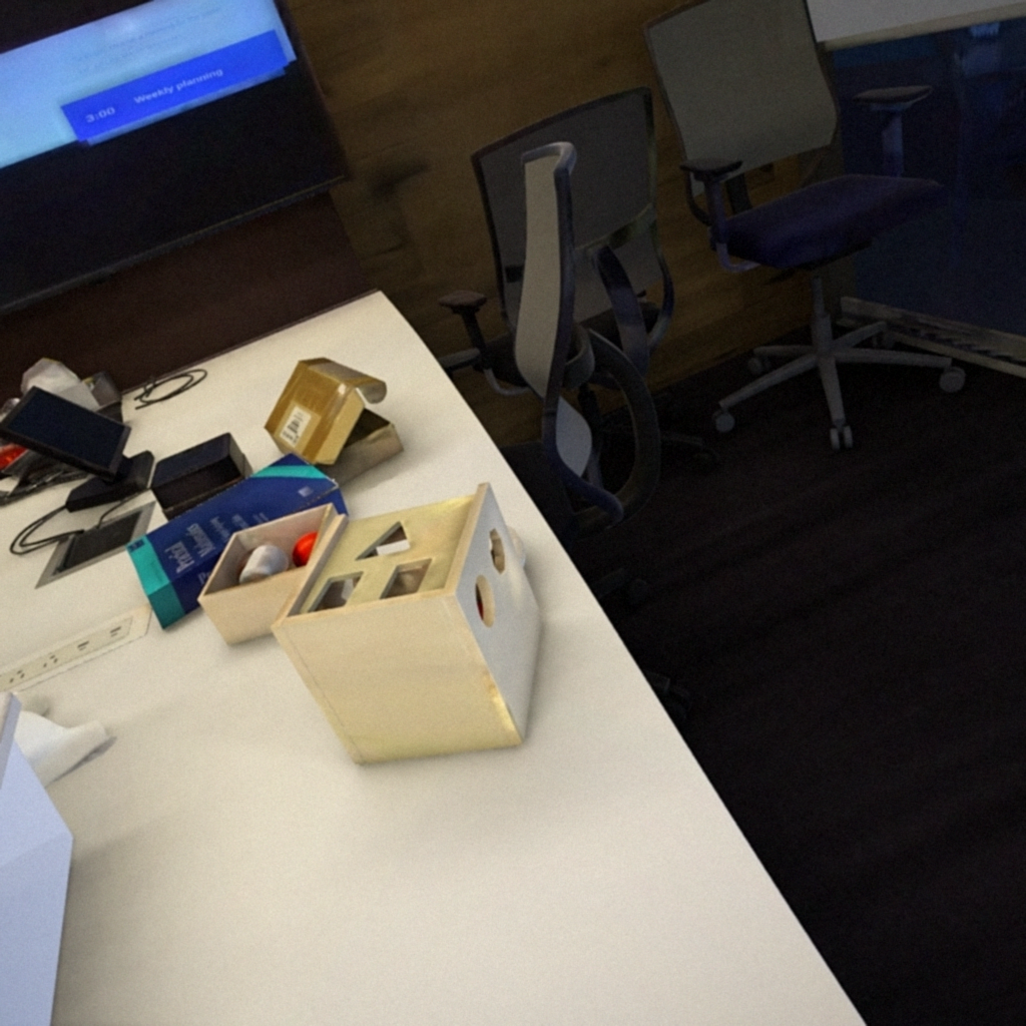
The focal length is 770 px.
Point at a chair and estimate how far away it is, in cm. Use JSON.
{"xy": [545, 169], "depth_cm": 131.1}
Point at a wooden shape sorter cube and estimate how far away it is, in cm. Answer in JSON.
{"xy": [419, 645], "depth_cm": 49.9}
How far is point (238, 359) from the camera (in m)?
1.916
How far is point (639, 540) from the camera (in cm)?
203.5
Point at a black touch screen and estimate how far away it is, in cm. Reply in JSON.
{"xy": [98, 434], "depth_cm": 131.7}
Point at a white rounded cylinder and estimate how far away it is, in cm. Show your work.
Pixel: (278, 559)
Edges: (245, 567), (286, 555)
Apparent size = sqrt((286 - 245)^2 + (567 - 555)^2) = 43 px
True size ≈ 4.3 cm
Distance from the camera = focal length * true size / apparent size = 770 * 4.3 / 43 = 77.0 cm
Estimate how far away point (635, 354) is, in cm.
188.0
